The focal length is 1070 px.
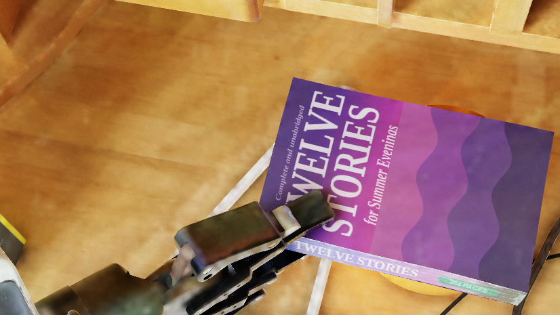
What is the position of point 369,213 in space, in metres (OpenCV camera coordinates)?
(0.054, 0.034, 0.650)

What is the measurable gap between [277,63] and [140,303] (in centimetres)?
25.5

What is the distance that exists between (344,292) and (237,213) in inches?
5.82

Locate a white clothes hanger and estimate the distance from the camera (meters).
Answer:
(243, 184), 0.742 meters

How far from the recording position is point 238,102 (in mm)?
773

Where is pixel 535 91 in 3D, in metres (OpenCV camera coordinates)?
(0.183, -0.047, 0.762)

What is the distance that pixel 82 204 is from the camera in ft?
2.470

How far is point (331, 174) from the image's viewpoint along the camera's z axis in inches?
25.97

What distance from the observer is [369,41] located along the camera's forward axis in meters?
0.784

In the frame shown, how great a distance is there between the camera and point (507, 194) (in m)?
0.654

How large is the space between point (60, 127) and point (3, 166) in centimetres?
4.8

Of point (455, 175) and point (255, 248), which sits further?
point (455, 175)

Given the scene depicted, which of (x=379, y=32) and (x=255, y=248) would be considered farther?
(x=379, y=32)

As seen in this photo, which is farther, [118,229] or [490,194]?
[118,229]

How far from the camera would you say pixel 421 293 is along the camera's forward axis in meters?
0.715

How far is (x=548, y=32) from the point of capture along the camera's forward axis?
0.602 metres

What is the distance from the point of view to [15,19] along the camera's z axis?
78.5 cm

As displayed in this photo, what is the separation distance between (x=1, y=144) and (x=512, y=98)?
36.9cm

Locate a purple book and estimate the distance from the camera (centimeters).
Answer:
(390, 160), 66.3 centimeters
